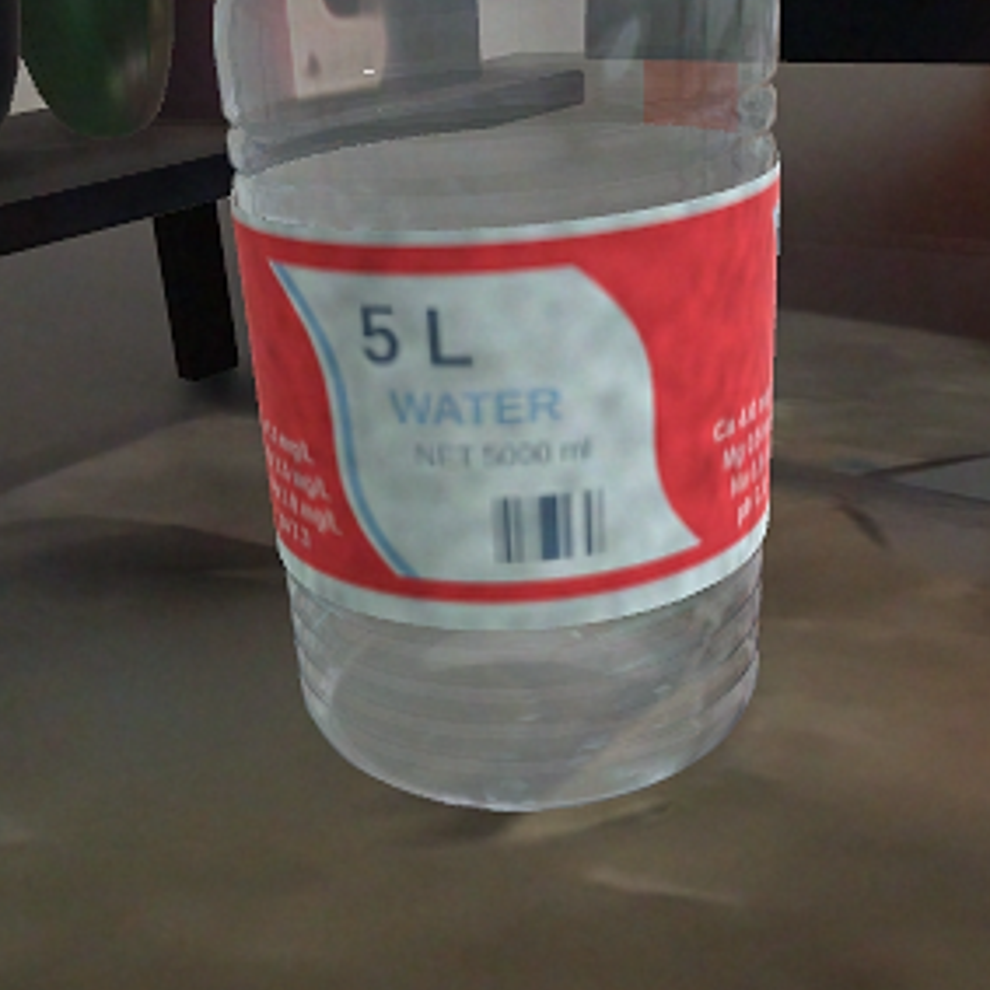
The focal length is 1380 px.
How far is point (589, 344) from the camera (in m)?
0.367
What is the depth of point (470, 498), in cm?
38.6
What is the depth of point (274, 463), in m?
0.435
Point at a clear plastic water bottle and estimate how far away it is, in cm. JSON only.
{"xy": [547, 145], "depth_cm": 34.5}
